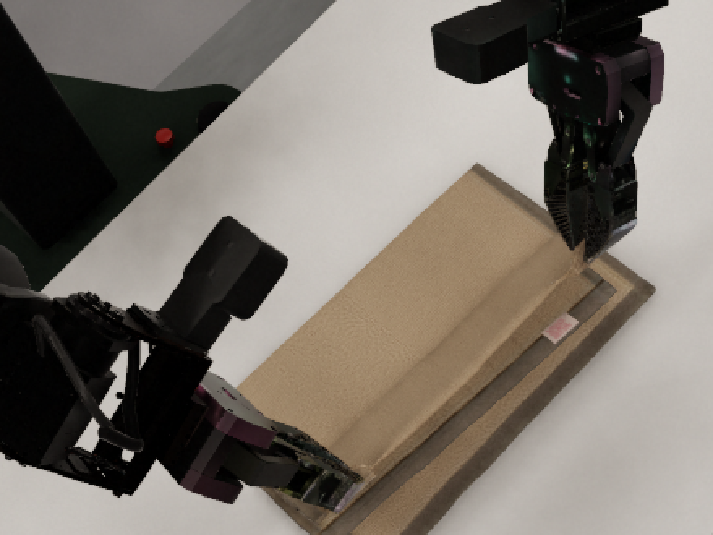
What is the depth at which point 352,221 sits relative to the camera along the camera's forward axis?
1.044 metres

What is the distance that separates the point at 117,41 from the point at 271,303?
1390 millimetres

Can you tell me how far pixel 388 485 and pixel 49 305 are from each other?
0.363 m

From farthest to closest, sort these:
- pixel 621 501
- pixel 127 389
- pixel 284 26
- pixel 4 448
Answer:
pixel 284 26 > pixel 621 501 > pixel 127 389 > pixel 4 448

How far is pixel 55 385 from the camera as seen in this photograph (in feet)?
2.059

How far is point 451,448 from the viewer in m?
0.920

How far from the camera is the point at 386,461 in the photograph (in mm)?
924

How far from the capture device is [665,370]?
924mm

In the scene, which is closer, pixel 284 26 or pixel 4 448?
pixel 4 448

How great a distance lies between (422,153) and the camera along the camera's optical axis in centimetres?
106.7

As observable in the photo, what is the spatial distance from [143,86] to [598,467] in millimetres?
1518

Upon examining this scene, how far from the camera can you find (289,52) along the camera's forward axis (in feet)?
3.780

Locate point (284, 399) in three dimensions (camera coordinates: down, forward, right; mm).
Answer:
(111, 961, -61)

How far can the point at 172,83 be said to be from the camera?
7.186 ft

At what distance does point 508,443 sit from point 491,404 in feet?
0.117

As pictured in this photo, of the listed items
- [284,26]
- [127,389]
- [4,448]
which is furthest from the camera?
[284,26]

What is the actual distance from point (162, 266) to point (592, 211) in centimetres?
41.5

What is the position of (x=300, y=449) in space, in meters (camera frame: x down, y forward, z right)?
(0.123, 0.767, -0.038)

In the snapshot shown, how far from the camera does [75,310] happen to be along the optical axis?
63.2 cm

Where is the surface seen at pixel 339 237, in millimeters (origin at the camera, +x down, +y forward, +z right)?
(-27, 1039, -15)

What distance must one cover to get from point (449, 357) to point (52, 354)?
0.372m

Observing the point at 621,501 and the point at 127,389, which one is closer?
the point at 127,389
